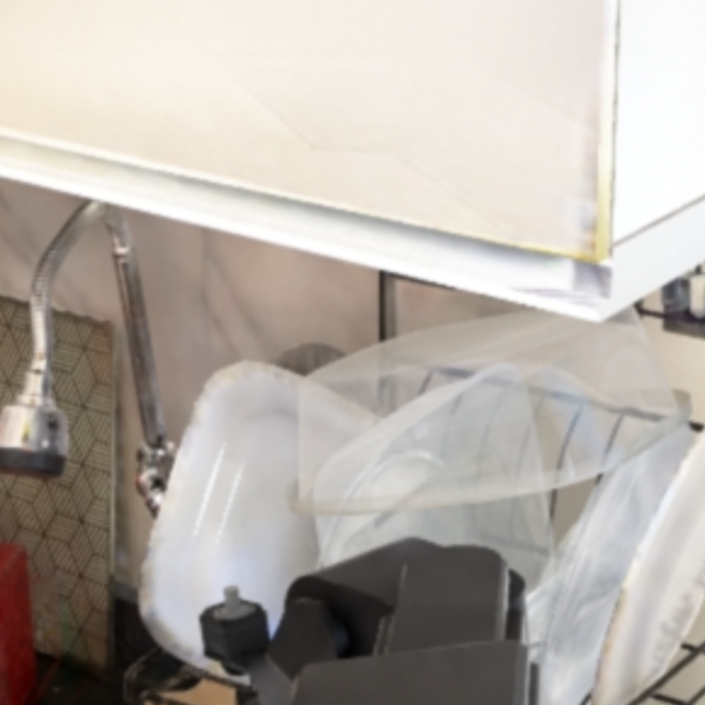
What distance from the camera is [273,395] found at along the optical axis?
1208 mm

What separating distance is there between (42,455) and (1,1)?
14.68 inches

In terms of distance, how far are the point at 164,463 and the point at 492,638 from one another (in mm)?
687

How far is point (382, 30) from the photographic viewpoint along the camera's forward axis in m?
0.882

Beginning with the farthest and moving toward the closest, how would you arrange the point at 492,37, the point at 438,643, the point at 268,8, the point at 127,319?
the point at 127,319 → the point at 268,8 → the point at 492,37 → the point at 438,643

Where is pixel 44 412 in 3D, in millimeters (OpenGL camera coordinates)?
(-206, -40, -1304)

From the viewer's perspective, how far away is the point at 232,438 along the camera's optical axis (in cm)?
118.1

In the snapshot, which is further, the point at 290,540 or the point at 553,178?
the point at 290,540

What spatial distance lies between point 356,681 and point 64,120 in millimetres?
471

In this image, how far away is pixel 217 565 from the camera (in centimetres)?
117.0

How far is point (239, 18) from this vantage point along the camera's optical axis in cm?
93.0

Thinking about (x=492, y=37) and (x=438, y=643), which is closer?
(x=438, y=643)

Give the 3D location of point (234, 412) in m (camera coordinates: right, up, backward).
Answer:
(-0.072, -0.036, -1.185)

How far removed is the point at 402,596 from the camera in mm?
761

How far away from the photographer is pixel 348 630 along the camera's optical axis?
812 millimetres

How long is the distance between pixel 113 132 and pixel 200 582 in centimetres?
30.2

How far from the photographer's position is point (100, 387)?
1538 millimetres
